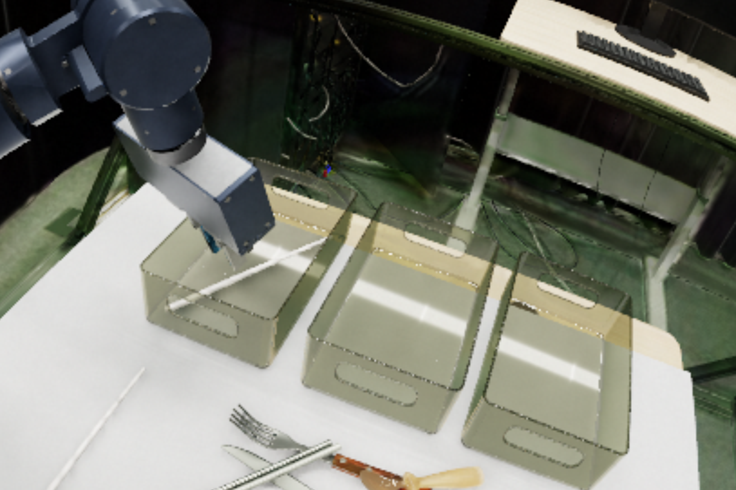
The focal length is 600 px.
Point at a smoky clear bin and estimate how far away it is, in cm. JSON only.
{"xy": [415, 295], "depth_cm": 72.9}
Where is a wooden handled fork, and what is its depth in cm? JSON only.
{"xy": [275, 442], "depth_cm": 54.9}
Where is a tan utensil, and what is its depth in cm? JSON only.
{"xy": [415, 483], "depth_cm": 52.1}
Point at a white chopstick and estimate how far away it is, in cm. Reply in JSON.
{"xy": [94, 431], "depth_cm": 51.3}
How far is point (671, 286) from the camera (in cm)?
193.3
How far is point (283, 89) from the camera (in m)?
1.579
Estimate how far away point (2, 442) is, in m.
0.484
